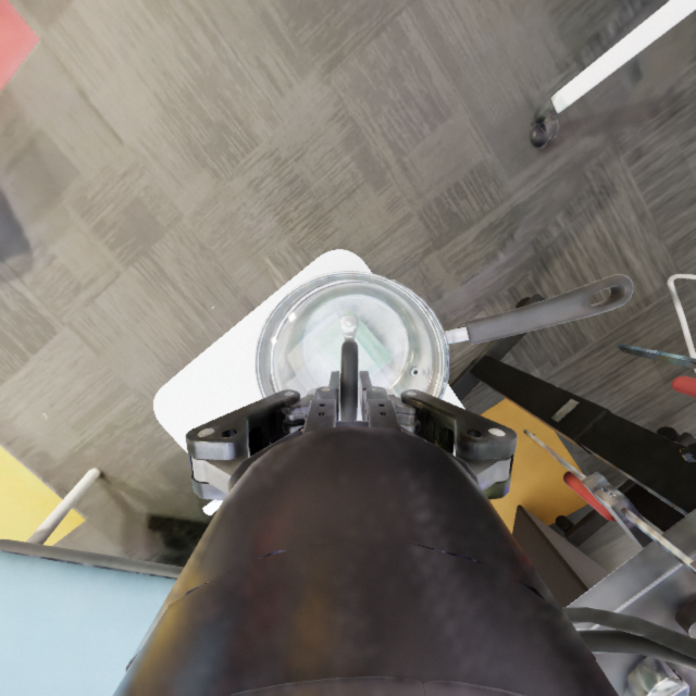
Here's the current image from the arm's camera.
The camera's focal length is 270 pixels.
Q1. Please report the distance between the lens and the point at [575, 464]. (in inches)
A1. It's 42.3 inches away.

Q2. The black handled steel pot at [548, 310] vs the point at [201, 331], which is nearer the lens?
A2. Should be the black handled steel pot at [548, 310].

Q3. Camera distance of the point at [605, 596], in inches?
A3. 10.9 inches, roughly.

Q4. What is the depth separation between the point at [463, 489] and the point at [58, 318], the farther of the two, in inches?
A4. Roughly 36.2 inches.

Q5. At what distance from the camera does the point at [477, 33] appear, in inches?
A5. 30.8 inches.

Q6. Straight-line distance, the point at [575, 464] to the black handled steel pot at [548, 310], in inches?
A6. It's about 48.9 inches.

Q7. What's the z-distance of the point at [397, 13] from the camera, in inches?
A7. It's about 30.5 inches away.

